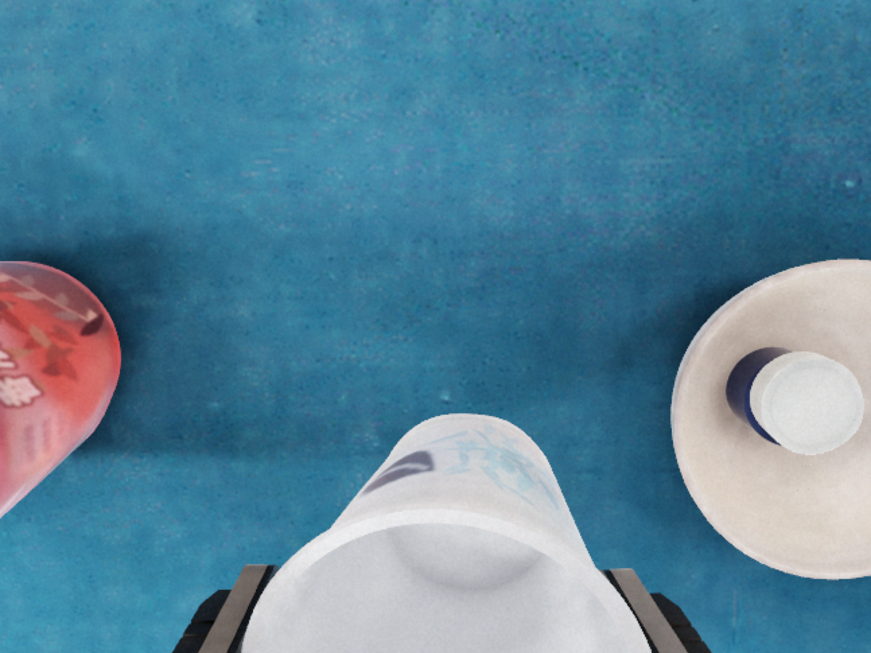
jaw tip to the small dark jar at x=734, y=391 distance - 175 mm.
